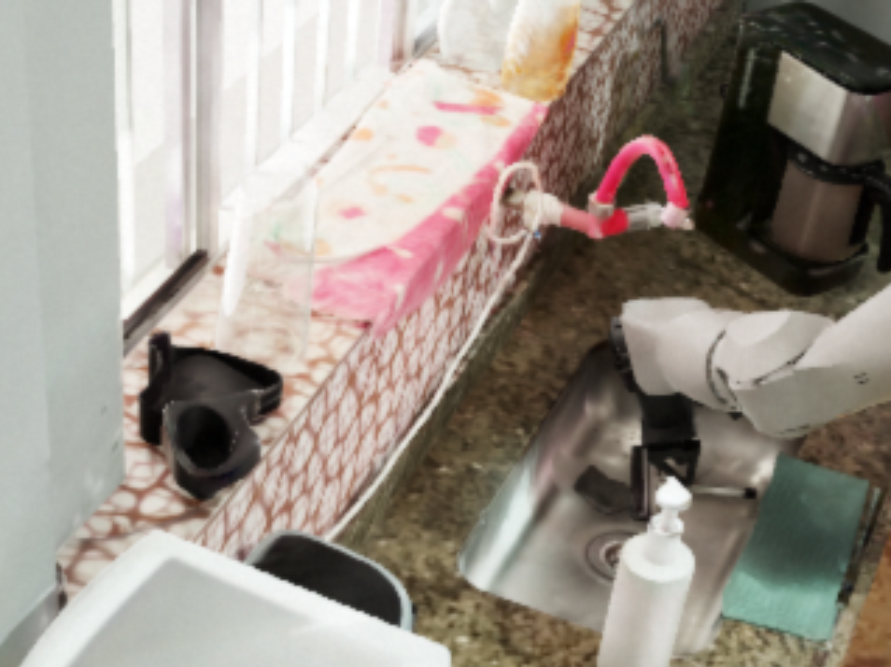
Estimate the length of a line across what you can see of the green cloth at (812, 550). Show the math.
True span: about 11.4 cm
Endpoints: (751, 534), (848, 560)
Span in the image = sqrt((848 - 751)^2 + (560 - 534)^2) = 100 px
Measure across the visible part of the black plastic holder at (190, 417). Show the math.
True span: about 12.5 cm
Endpoints: (137, 399), (260, 442)
Span in the image = sqrt((260 - 137)^2 + (442 - 399)^2) = 130 px
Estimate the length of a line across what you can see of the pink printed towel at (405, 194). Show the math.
True span: about 18.5 cm
Endpoints: (333, 154), (476, 235)
Span in the image = sqrt((476 - 333)^2 + (235 - 154)^2) = 164 px
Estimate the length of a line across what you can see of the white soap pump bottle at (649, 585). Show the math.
True span: about 7.2 cm
Endpoints: (616, 576), (686, 595)
Span in the image = sqrt((686 - 616)^2 + (595 - 576)^2) = 73 px
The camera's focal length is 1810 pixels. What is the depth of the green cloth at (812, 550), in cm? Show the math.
Depth = focal length * true span / span in the image = 1810 * 11.4 / 100 = 206.3 cm
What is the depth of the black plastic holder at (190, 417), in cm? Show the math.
Depth = focal length * true span / span in the image = 1810 * 12.5 / 130 = 174.0 cm
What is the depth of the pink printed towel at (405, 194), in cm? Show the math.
Depth = focal length * true span / span in the image = 1810 * 18.5 / 164 = 204.2 cm
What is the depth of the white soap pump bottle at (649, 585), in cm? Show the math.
Depth = focal length * true span / span in the image = 1810 * 7.2 / 73 = 178.5 cm
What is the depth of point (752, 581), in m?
2.029
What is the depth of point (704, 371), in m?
1.879
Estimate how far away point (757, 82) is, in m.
2.412
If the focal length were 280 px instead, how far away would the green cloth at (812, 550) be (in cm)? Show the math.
Depth = focal length * true span / span in the image = 280 * 11.4 / 100 = 31.9 cm
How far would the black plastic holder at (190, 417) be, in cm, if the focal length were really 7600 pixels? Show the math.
Depth = focal length * true span / span in the image = 7600 * 12.5 / 130 = 730.8 cm
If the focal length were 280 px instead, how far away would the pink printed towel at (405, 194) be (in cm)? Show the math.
Depth = focal length * true span / span in the image = 280 * 18.5 / 164 = 31.6 cm
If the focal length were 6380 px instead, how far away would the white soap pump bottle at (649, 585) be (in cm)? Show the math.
Depth = focal length * true span / span in the image = 6380 * 7.2 / 73 = 629.3 cm
